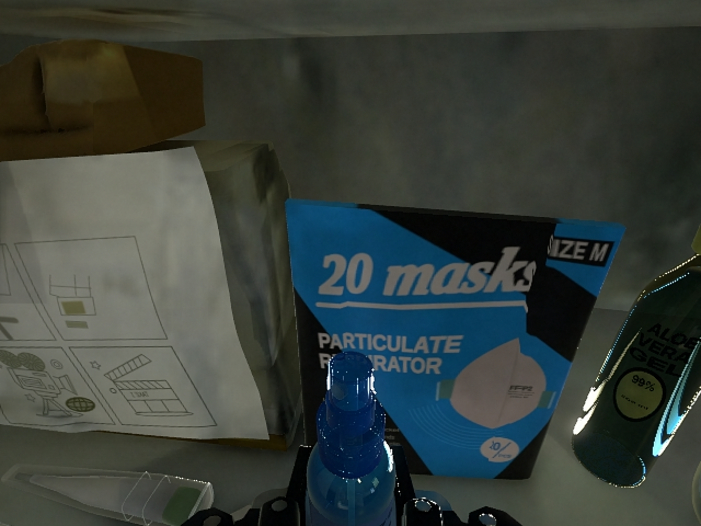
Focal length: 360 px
Checking: how far is the surface at column 538, row 37 from my camera right now? Answer in a sentence.
Answer: The estimated depth of the surface at column 538, row 37 from the camera is 27.0 cm.
Give the depth of the green bottle at column 635, row 389 relative to the camera. Answer in a sentence.
Answer: The distance between the lens and the green bottle at column 635, row 389 is 17.8 cm.
Please report the distance between the lens and the surface at column 437, row 478. Answer in a sentence.
Answer: In this image, the depth of the surface at column 437, row 478 is roughly 21.2 cm.
What's the z-distance of the surface at column 157, row 318 from the camera? Answer in a sentence.
Answer: From where the picture was taken, the surface at column 157, row 318 is about 17.4 cm away.
Depth estimate for the surface at column 272, row 408, please. Answer in a sentence.
Answer: The photo places the surface at column 272, row 408 at a depth of 22.7 cm.
Estimate the camera's range to the surface at column 543, row 406. Answer in a sentence.
Answer: The z-distance from the camera to the surface at column 543, row 406 is 18.0 cm.
What's the z-distance of the surface at column 89, row 67 from the camera? Answer in a sentence.
Answer: Along the camera's viewing axis, the surface at column 89, row 67 is 16.1 cm out.
In three-dimensional space, how far apart are the green bottle at column 635, row 389 and the surface at column 157, row 318? Answer in a sentence.
Answer: From the green bottle at column 635, row 389 to the surface at column 157, row 318 it is 23.7 cm.
